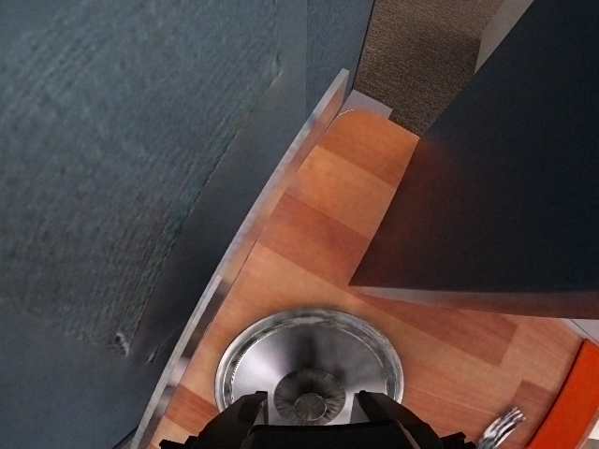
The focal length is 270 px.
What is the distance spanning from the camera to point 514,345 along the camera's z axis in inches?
4.60

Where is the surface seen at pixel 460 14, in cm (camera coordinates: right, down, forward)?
(72.1, -93.8, 78.9)

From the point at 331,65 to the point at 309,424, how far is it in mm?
438

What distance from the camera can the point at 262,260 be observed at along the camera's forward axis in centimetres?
12.7

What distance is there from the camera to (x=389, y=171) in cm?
13.3

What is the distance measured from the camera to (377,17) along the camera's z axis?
2.530 ft

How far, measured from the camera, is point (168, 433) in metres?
0.11

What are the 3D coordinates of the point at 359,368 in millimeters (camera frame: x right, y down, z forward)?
(29, 70, 117)

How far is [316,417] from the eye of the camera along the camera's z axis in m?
0.10

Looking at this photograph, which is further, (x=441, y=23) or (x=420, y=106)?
(x=441, y=23)

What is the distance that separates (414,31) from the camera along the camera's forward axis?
29.96 inches

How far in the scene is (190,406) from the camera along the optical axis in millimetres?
116

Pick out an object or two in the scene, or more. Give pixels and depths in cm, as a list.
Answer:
- fork (493, 429): 10.6 cm

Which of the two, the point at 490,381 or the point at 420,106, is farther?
the point at 420,106

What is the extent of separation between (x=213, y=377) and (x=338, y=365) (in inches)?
2.51

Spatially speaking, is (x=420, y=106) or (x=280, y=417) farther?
(x=420, y=106)

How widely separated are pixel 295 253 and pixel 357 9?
16.60 inches

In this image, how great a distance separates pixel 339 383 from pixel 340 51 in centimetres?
44.2
